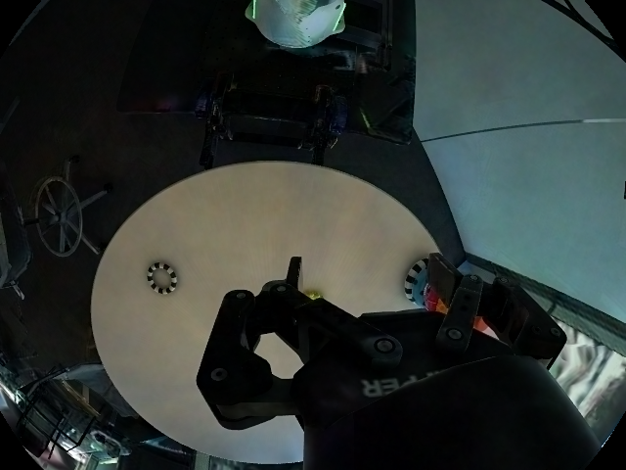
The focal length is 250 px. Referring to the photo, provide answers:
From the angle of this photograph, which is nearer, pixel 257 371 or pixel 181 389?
pixel 257 371

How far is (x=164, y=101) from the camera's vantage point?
365 millimetres

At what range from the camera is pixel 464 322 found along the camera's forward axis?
0.074 m

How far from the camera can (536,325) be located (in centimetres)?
6.7

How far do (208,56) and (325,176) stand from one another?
327 mm

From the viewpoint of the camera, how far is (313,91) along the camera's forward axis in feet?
1.336

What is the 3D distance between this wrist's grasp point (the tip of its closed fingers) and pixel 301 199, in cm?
25.7

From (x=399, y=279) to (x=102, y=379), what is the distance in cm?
190.3

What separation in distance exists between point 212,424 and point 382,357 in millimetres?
695

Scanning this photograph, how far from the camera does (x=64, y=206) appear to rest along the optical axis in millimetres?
999

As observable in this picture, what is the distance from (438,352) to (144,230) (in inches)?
17.88

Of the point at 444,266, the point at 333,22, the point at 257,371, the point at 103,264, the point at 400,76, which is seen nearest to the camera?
the point at 257,371

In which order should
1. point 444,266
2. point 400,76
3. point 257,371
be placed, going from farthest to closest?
point 400,76 → point 444,266 → point 257,371

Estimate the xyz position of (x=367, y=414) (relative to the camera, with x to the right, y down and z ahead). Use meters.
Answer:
(0.010, 0.034, 0.038)

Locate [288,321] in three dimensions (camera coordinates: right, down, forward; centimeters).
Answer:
(-1.2, 4.2, 11.4)

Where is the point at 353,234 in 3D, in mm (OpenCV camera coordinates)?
(73, -1, 441)

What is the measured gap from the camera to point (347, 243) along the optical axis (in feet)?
1.452

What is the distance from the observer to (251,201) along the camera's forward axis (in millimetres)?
395

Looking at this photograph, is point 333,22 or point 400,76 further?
point 400,76

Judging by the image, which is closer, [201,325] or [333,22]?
[333,22]

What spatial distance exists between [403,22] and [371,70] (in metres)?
0.196

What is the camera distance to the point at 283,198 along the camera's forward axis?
0.404 m

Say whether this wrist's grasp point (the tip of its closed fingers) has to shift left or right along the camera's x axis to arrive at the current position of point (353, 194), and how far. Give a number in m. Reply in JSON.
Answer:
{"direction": "right", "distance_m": 0.035}

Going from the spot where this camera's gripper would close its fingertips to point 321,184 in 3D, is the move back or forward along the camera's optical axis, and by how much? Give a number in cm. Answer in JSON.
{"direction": "forward", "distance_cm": 24.0}

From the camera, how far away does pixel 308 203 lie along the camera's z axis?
16.28 inches

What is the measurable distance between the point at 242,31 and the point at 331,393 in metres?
0.544

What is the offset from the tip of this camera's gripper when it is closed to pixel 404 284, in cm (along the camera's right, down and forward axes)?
(15.6, 8.6, 31.7)
